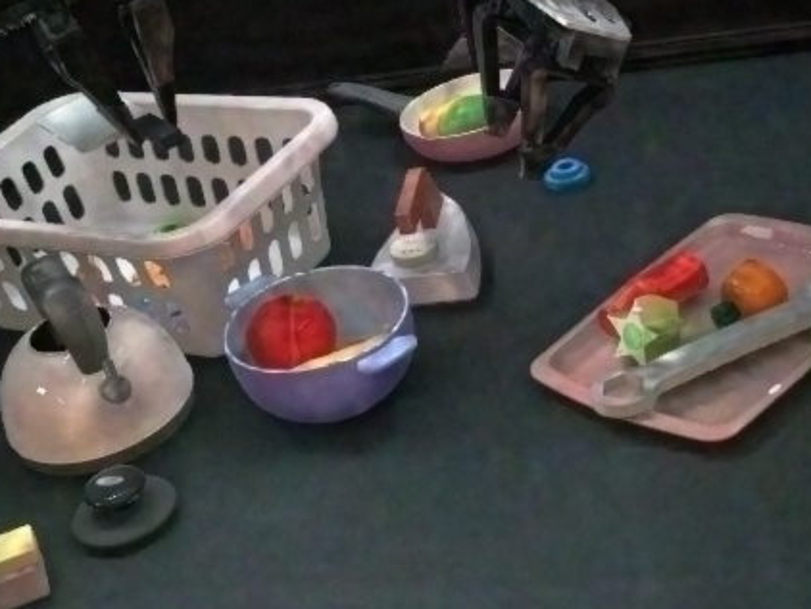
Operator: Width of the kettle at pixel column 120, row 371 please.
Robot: About 11.1 cm across.
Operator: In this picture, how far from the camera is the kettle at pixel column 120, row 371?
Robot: It's about 90.8 cm away.
